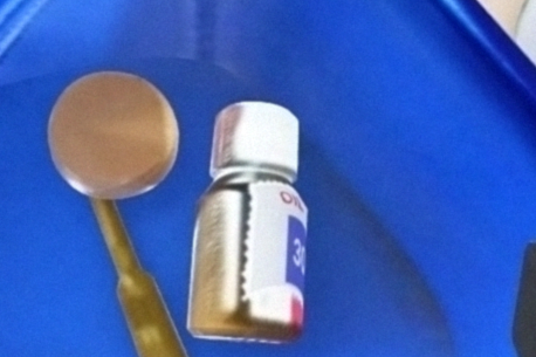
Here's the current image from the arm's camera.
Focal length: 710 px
the small bottle at pixel <254, 253> end-to-end length (m) = 0.051
width across the small bottle at pixel <254, 253> (m) = 0.033
